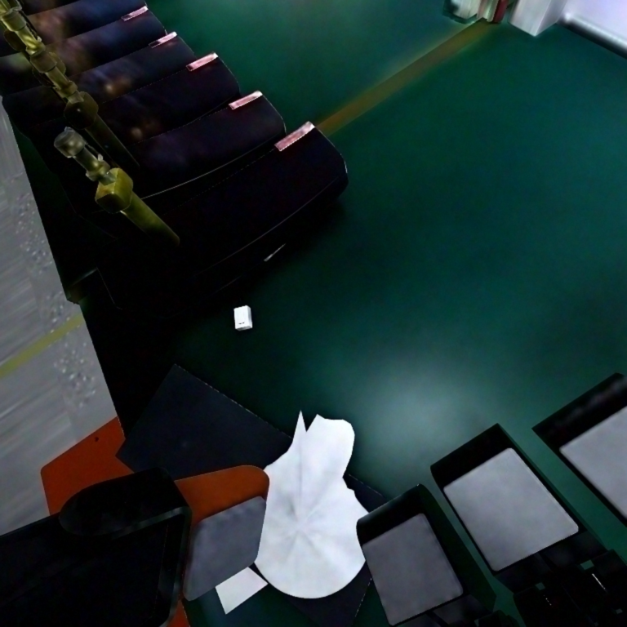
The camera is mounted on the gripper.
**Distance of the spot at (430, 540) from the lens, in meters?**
The distance from the camera to the spot at (430, 540) is 0.093 meters.

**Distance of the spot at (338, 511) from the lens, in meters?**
The distance from the camera to the spot at (338, 511) is 0.187 meters.

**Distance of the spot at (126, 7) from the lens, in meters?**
The distance from the camera to the spot at (126, 7) is 0.367 meters.

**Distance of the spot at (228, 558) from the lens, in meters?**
The distance from the camera to the spot at (228, 558) is 0.089 meters.

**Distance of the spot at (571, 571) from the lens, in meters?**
The distance from the camera to the spot at (571, 571) is 0.081 meters.

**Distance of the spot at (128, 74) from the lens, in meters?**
The distance from the camera to the spot at (128, 74) is 0.307 meters.

